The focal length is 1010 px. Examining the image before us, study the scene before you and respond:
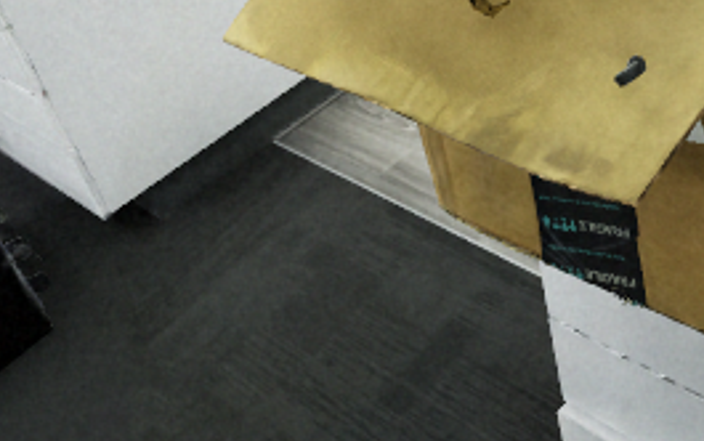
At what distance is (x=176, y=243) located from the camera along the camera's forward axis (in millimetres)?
2101

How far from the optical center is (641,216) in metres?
0.482

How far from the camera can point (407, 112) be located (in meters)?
0.374

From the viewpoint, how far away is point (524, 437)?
155.8 centimetres

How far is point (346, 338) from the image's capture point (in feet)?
5.899

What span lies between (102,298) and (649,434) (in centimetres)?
127.4

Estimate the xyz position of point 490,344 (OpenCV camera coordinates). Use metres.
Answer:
(0.233, 0.206, 1.706)

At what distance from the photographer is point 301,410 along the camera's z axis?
170.8cm

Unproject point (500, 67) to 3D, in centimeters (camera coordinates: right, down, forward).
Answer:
(5.4, -5.6, 36.4)

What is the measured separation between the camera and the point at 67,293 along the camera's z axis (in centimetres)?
206.4

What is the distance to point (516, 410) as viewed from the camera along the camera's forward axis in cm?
159.6

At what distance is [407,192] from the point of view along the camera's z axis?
2.040 meters

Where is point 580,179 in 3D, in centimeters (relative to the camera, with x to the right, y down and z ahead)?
(7.4, -1.3, 32.2)
